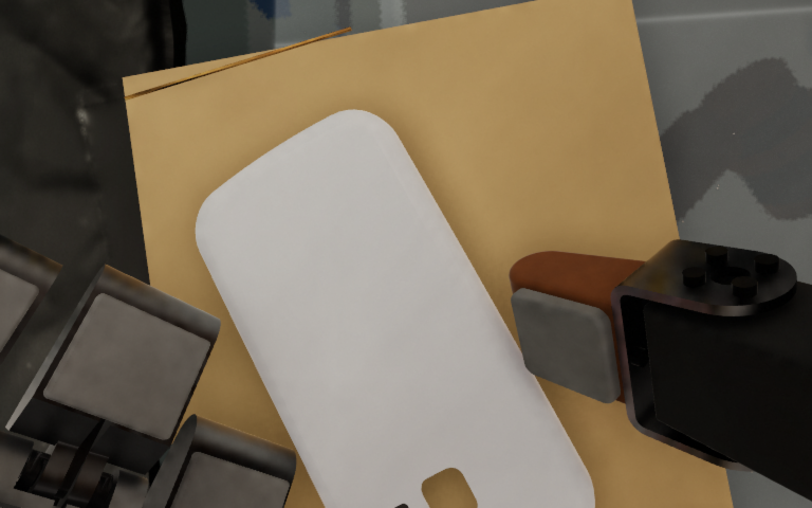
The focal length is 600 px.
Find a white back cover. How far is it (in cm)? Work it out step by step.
Location: (404, 311)
Edge pixels: (278, 413), (489, 296)
Size in the image = √((489 - 278)² + (413 - 296)²) = 241 px
True size ≈ 6.3 cm
Depth = focal length · true size / size in the image = 600 · 6.3 / 241 = 15.7 cm
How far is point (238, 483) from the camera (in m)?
0.147
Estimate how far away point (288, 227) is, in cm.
15.9
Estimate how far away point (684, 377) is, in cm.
11.0
